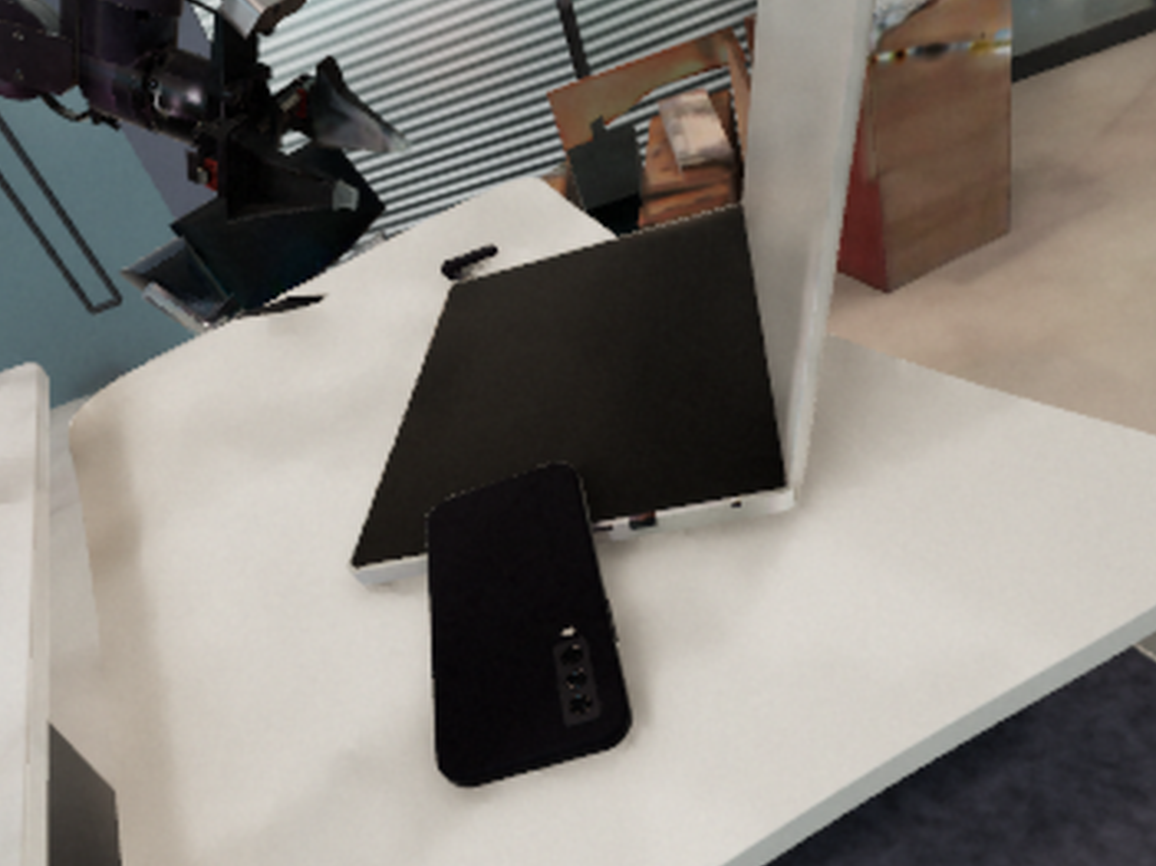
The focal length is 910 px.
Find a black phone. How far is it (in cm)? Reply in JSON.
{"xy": [485, 554], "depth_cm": 42.7}
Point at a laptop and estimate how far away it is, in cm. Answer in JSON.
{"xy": [522, 353], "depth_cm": 58.4}
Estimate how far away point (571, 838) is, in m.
0.33
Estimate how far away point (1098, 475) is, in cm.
37.3
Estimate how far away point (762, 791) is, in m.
0.32
